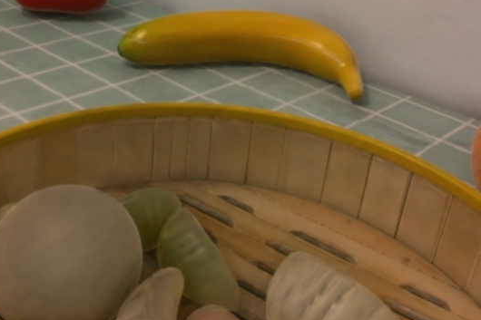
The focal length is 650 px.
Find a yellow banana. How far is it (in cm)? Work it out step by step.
Pixel: (243, 27)
Opposite edges: (137, 26), (358, 63)
Size in pixels = sqrt((358 - 137)^2 + (63 - 26)^2) = 224 px
Physical size ≈ 16.3 cm
Depth = focal length * physical size / size in pixels = 650 * 16.3 / 224 = 47.3 cm
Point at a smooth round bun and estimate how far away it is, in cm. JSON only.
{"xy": [81, 250], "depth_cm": 19.1}
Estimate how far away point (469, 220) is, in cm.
23.8
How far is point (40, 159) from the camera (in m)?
0.266
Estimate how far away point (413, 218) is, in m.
0.261
